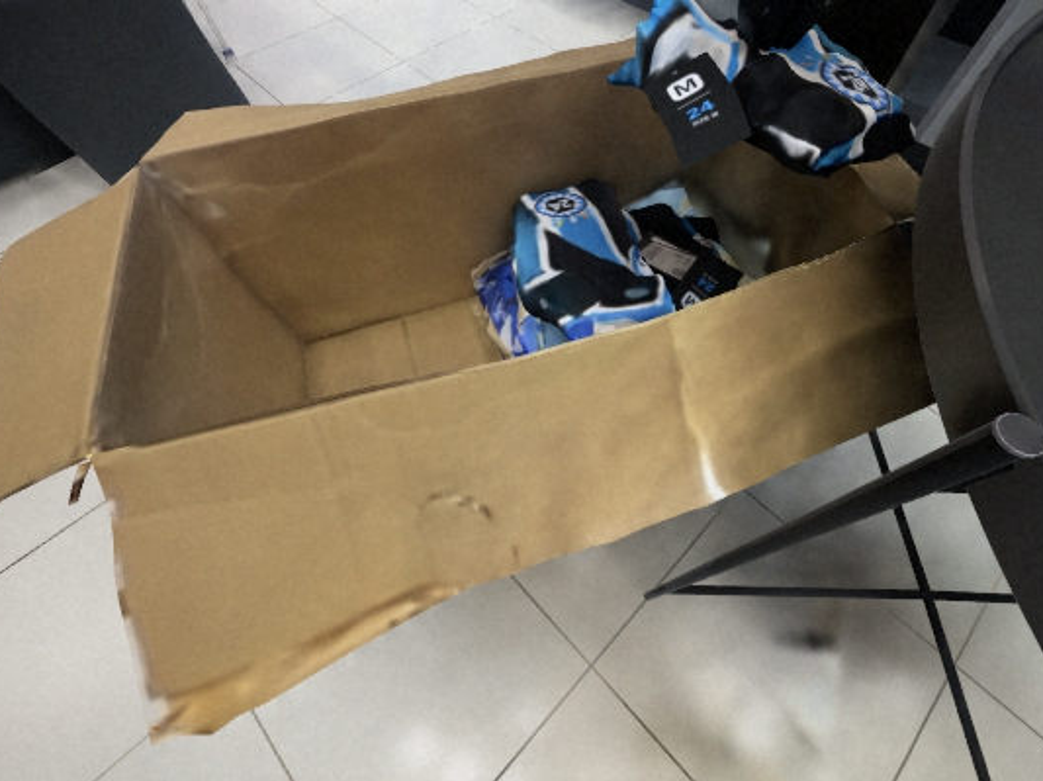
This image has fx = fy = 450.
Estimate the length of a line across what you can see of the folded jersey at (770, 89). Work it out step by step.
Physical size ≈ 23.9 cm
Edges: (607, 78), (899, 98)
Apparent size = √((899 − 607)² + (98 − 78)²) = 293 px
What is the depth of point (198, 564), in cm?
28.7
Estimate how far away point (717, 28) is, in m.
0.37
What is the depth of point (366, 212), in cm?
55.0
